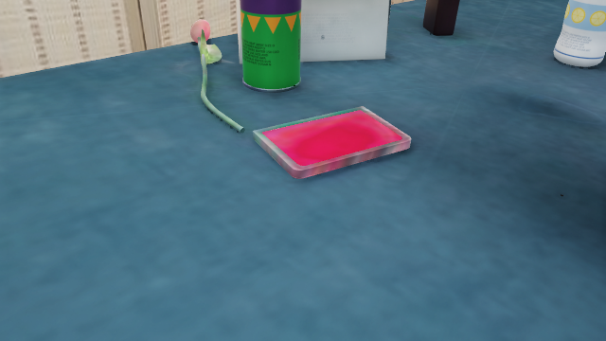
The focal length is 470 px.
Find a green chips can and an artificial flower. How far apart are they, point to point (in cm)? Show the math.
Green chips can: at (263, 73), depth ≈ 54.6 cm
Artificial flower: at (206, 54), depth ≈ 64.7 cm
Gap across the image ≈ 9.9 cm
Depth gap = 64.7 - 54.6 = 10.1 cm
Total distance = √(gap across the image² + depth gap²) = √(9.9² + 10.1²) = 14.1 cm
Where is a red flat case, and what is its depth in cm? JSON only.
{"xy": [302, 155], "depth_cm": 41.4}
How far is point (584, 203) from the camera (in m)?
0.377
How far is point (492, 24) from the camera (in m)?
0.854
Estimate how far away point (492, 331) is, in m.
0.267
